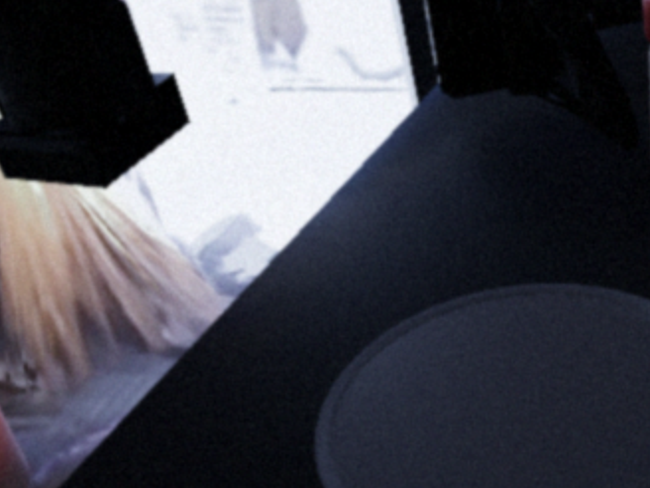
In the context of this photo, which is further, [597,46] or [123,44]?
[123,44]

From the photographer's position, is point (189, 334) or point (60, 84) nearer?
point (60, 84)

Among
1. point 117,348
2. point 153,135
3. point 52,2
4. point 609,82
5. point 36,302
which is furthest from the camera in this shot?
point 117,348

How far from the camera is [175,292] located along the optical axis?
1.758m

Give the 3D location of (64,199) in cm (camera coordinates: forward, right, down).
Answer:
(163.1, -40.0, -6.8)

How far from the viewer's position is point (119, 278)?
175.7 cm

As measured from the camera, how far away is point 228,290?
190.0 centimetres

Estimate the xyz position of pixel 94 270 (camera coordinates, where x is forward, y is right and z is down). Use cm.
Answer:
(172.5, -37.7, 4.5)

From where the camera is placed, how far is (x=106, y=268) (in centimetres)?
170.0

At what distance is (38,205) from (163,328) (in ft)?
0.987

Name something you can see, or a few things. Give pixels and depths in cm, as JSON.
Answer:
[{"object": "straw broom", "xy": [131, 300], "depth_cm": 175.8}]

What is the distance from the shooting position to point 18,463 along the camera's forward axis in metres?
1.462

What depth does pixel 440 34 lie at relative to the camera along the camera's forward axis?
0.417 m

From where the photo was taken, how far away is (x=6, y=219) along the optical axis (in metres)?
1.598

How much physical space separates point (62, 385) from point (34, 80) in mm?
1395

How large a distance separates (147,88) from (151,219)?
1.429 metres

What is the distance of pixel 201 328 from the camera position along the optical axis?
5.954ft

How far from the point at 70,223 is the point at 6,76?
4.077 ft
